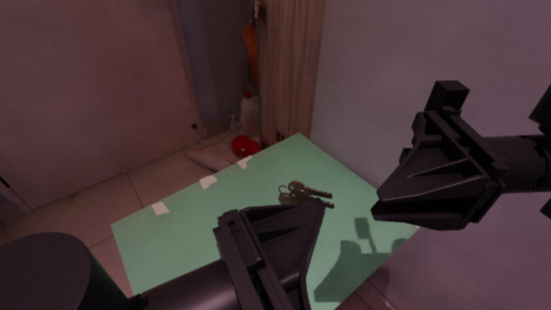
Distance from camera: which is greater, the spot at (x=191, y=224) or the keys located at (x=298, y=187)?
The spot at (x=191, y=224).
Distance from camera: which is greater, the spot at (x=163, y=253) or the spot at (x=248, y=209)?
The spot at (x=163, y=253).
Distance from camera: which is greater, the spot at (x=340, y=245) or the spot at (x=67, y=249)?
The spot at (x=340, y=245).
Distance from camera: which is greater, the spot at (x=373, y=194) or the spot at (x=364, y=264)?
The spot at (x=373, y=194).
How far is the spot at (x=340, y=245) from the keys located at (x=298, y=187)?
Around 17.8 in.
